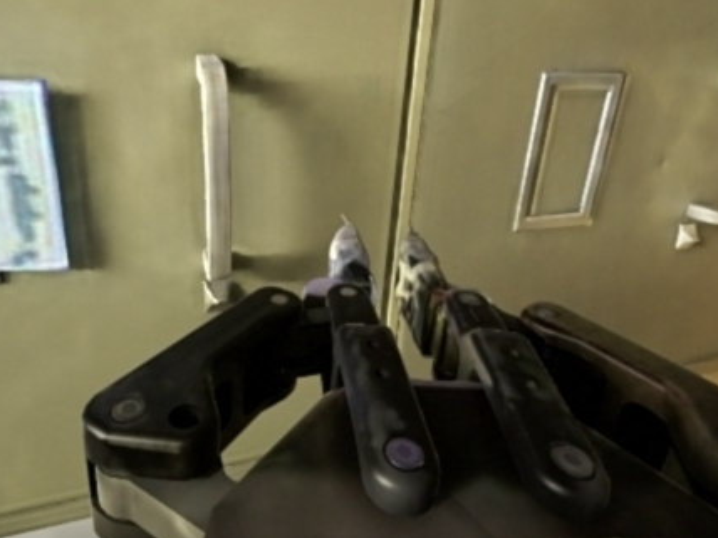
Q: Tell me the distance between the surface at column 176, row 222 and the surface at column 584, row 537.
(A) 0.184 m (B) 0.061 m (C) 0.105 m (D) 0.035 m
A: A
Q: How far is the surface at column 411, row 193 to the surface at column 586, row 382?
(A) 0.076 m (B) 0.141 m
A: B
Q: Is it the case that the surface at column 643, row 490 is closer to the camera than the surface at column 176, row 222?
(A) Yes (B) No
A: A
